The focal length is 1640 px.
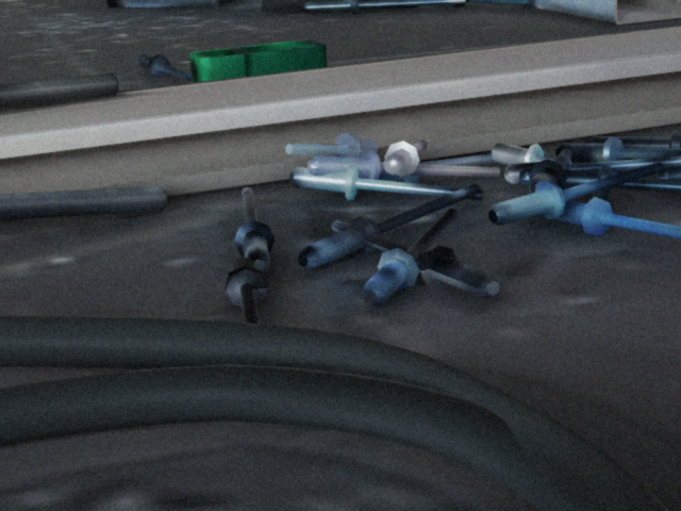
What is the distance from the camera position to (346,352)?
0.241 m

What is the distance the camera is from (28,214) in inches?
13.32

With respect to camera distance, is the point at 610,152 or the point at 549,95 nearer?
the point at 610,152

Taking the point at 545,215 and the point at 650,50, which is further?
the point at 650,50

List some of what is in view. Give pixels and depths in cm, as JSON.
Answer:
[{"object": "dark bar", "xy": [35, 203], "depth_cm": 33.9}, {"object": "grey cord", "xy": [325, 382], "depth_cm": 22.7}, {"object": "small dark fastener", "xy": [158, 62], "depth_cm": 53.7}]

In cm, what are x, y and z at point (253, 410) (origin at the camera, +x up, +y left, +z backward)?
(-2.2, 1.2, -23.0)

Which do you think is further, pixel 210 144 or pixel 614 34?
pixel 614 34

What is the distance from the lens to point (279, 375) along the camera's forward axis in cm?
23.0

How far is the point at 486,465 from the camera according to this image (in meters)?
0.207

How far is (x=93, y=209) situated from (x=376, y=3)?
1.120 ft

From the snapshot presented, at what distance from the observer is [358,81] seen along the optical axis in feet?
1.307

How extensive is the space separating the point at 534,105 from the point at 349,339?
0.608 ft

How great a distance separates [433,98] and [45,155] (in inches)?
3.63

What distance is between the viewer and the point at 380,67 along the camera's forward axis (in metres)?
0.417

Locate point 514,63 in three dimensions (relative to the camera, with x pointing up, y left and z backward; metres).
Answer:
(0.048, -0.044, -0.413)

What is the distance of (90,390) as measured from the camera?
0.231m

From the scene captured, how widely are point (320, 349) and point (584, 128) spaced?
183mm

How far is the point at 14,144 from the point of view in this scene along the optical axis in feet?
1.160
